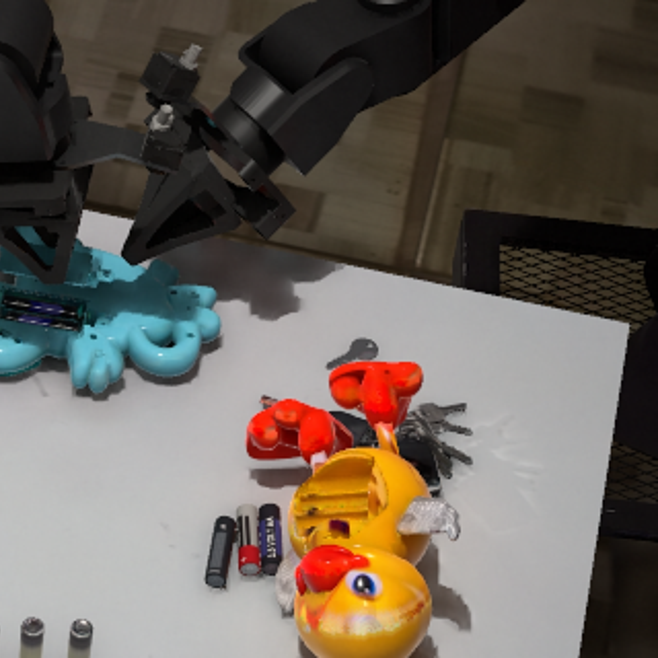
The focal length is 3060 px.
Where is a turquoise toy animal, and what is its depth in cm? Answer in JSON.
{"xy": [11, 346], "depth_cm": 199.8}
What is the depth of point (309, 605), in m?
1.83
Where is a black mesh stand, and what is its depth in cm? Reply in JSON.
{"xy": [531, 233], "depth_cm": 258.3}
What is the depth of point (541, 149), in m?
3.63
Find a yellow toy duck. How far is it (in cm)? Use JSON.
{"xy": [387, 513], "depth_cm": 185.1}
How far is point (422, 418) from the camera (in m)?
2.01
